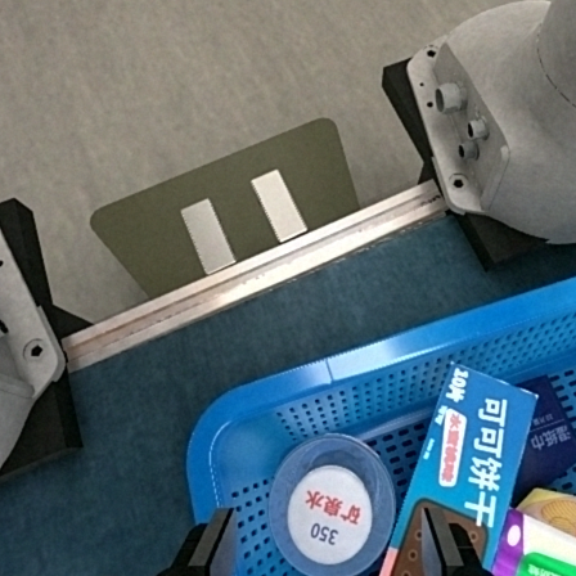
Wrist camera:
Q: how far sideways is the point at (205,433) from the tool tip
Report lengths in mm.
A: 69 mm to the left
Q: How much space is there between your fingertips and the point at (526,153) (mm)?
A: 258 mm
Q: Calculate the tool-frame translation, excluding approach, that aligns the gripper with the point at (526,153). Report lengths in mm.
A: 127 mm to the right, then 163 mm up
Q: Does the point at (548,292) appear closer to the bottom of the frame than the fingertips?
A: no
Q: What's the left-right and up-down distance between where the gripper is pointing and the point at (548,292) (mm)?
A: 128 mm to the right, then 75 mm up
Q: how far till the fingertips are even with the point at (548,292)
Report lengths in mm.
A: 122 mm
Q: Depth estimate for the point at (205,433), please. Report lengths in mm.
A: 286 mm
